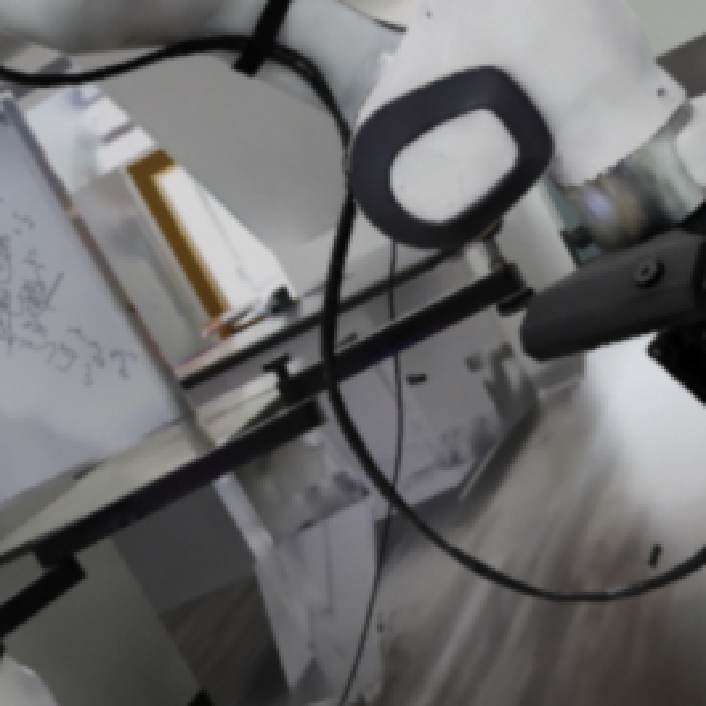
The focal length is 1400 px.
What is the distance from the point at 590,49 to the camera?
2.370 feet

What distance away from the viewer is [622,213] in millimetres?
754

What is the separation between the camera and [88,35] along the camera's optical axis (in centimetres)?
76.1

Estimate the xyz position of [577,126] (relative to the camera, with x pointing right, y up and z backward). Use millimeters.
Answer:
(118, 119, -739)

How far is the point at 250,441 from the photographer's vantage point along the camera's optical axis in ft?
4.290

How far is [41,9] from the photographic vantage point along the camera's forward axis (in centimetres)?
73.6

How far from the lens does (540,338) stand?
0.774 metres

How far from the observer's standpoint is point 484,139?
0.731 meters

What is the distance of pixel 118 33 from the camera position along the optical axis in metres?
0.773

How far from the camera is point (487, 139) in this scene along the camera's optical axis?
2.397 ft
